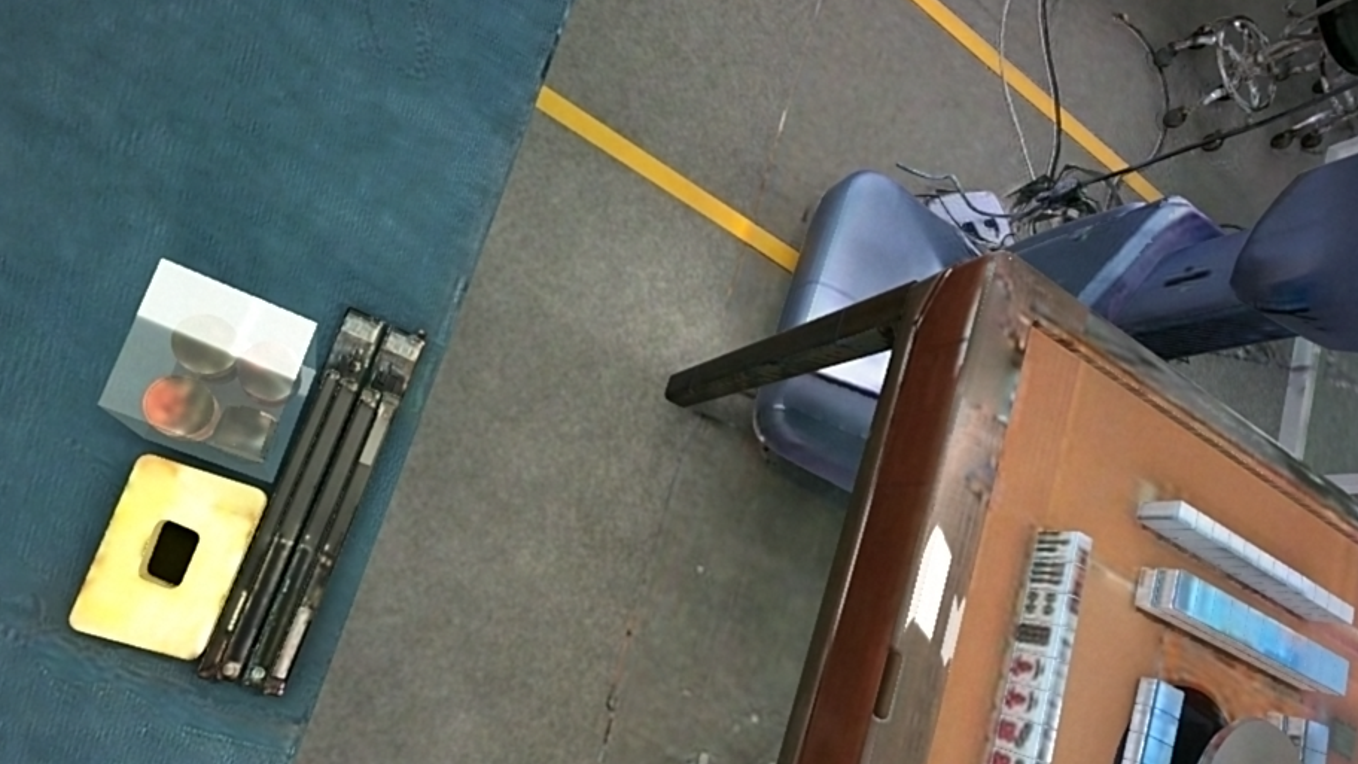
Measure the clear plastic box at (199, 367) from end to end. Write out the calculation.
Actual span ≈ 10.7 cm
Endpoints: (126, 337), (300, 410)
Span in pixels = √((300 - 126)² + (410 - 337)²) = 189 px
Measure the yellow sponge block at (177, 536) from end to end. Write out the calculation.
Actual span ≈ 10.8 cm
Endpoints: (132, 644), (204, 472)
Span in pixels = √((204 - 132)² + (644 - 472)²) = 186 px
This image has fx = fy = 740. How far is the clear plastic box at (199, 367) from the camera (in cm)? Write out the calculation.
Distance from the camera = focal length × actual span / span in pixels = 740 × 10.7 / 189 = 41.9 cm
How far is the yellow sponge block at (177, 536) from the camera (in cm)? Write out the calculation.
Distance from the camera = focal length × actual span / span in pixels = 740 × 10.8 / 186 = 43.0 cm
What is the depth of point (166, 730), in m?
0.47
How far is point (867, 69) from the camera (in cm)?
175.1
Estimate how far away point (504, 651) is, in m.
1.32
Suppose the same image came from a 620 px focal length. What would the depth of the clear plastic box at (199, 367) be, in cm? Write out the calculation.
Distance from the camera = focal length × actual span / span in pixels = 620 × 10.7 / 189 = 35.1 cm
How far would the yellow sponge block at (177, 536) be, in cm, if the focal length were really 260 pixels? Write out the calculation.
Distance from the camera = focal length × actual span / span in pixels = 260 × 10.8 / 186 = 15.1 cm
